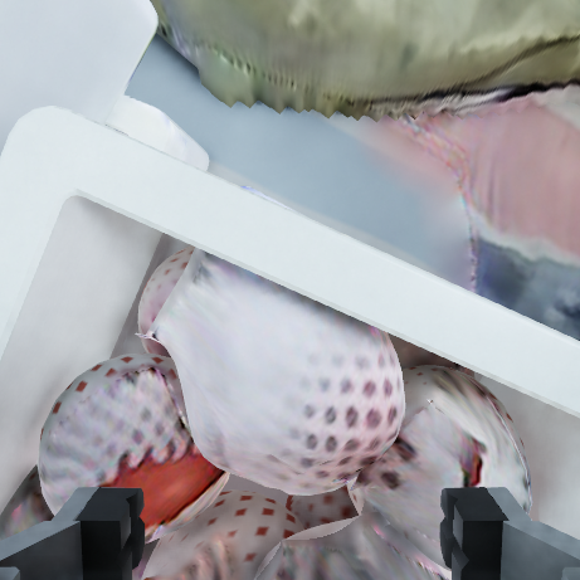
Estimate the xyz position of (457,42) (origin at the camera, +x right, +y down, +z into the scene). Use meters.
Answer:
(0.108, -0.160, 0.350)

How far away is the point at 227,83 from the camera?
415 millimetres

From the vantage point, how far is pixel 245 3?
12.47 inches

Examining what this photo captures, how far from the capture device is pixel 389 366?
7.16 inches

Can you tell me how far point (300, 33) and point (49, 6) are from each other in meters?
0.178

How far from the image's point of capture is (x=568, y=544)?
10.5 centimetres

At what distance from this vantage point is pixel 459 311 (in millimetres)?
145

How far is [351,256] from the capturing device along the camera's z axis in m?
0.143

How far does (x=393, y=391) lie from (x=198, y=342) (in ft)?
0.213

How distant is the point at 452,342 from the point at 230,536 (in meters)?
0.122

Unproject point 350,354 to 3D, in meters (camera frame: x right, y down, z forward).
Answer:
(0.019, 0.019, 0.170)

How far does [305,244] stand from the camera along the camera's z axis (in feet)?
0.470

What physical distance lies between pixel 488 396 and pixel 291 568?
0.096 meters

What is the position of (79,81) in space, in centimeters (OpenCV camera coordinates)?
(-9.0, -9.0, 23.7)

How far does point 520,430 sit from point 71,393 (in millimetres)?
181

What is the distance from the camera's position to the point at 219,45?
374mm

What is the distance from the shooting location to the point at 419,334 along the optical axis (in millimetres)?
146
